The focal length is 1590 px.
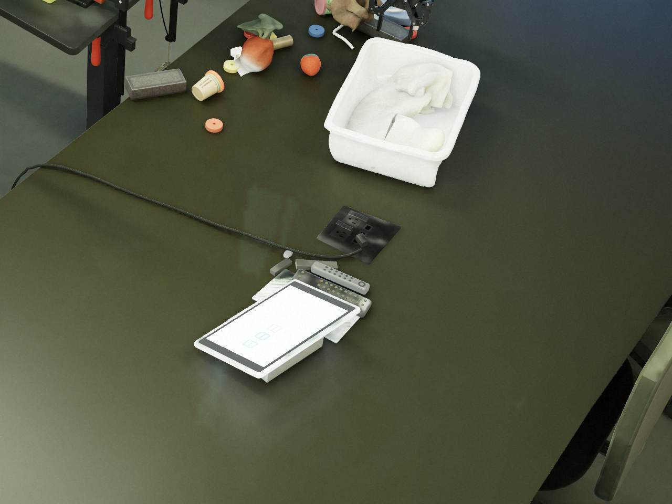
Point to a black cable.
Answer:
(197,217)

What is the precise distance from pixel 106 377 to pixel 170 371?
11.6 cm

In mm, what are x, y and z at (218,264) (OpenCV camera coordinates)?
(-230, 25, 3098)

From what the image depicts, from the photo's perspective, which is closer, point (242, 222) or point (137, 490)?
point (137, 490)

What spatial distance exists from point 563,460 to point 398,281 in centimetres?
49.4

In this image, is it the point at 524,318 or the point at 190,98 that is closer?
the point at 524,318

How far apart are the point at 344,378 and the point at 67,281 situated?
0.56m

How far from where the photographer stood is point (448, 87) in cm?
349.4

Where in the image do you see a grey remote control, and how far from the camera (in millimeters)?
(319, 268), 3102 millimeters

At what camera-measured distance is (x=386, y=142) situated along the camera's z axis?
3.26 meters

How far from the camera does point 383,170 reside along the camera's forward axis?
3333 mm

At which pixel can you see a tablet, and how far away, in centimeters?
(271, 322), 291.7 centimeters

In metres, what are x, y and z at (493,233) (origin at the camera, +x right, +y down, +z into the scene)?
(0.323, -0.038, 3.264)

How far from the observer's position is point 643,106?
3642mm

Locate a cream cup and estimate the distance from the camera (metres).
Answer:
(209, 85), 3.441 metres

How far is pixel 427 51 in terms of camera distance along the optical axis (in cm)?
351.2

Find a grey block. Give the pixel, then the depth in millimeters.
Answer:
(148, 83), 3435 millimeters

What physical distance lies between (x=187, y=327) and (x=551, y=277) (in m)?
0.75

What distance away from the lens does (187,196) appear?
3232 millimetres

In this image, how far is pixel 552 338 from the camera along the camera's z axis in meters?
3.06

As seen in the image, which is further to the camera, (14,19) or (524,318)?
(14,19)

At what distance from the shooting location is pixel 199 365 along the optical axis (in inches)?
114.27
